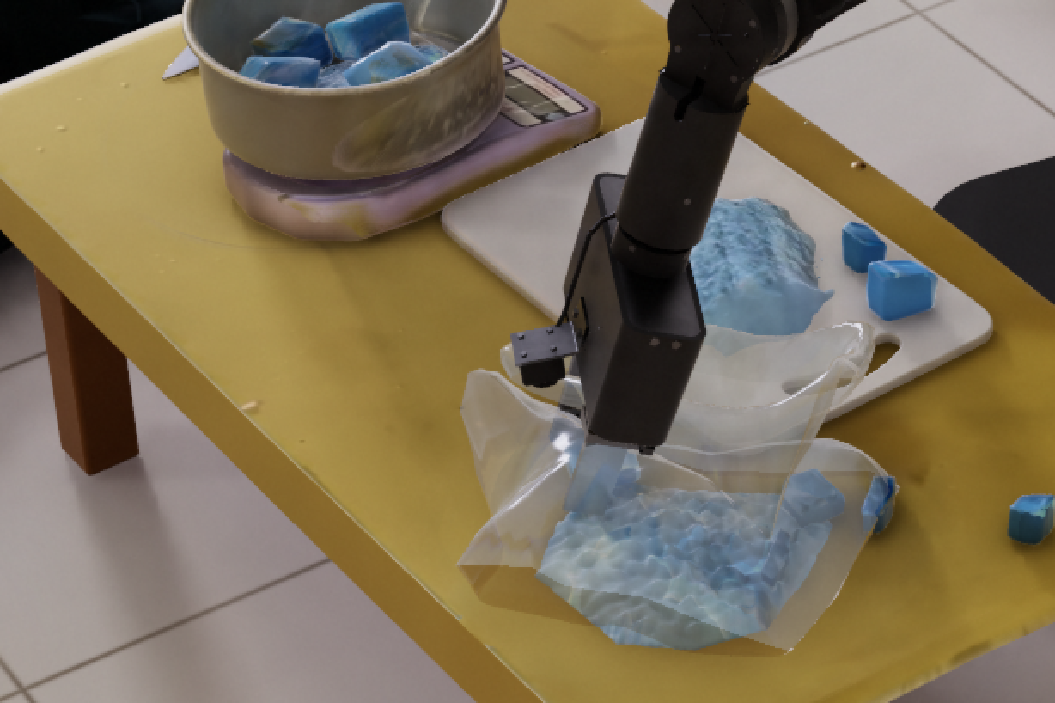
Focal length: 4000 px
From the lens, the blue wax chunk at x=906, y=298 is about 2.31 m away.
The dark blue wax chunk at x=872, y=246 appears at a camera distance of 2.34 m.
A straight line from the dark blue wax chunk at x=872, y=246 to the blue wax chunk at x=906, y=298 would be 0.05 m long.
